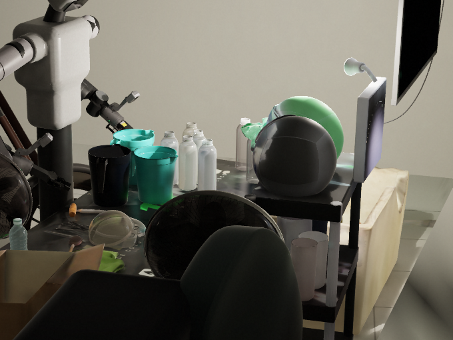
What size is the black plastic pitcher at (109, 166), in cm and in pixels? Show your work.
Physical span ≈ 23.5 cm
Edges: (109, 144), (109, 207)
Span in pixels = 207 − 144 = 63 px
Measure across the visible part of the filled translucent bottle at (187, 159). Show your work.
Physical span ≈ 20.3 cm
Edges: (187, 135), (187, 190)
Span in pixels = 190 − 135 = 55 px
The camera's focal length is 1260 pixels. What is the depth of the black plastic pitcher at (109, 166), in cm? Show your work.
Depth = focal length × physical span ÷ span in pixels = 1260 × 23.5 ÷ 63 = 470.0 cm
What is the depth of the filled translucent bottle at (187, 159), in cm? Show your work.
Depth = focal length × physical span ÷ span in pixels = 1260 × 20.3 ÷ 55 = 465.1 cm
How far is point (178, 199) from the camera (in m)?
3.620
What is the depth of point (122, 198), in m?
4.487
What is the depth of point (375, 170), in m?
5.624
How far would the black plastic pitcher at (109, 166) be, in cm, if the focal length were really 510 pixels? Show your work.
Depth = focal length × physical span ÷ span in pixels = 510 × 23.5 ÷ 63 = 190.2 cm
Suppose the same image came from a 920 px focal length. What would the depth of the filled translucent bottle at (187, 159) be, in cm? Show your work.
Depth = focal length × physical span ÷ span in pixels = 920 × 20.3 ÷ 55 = 339.6 cm
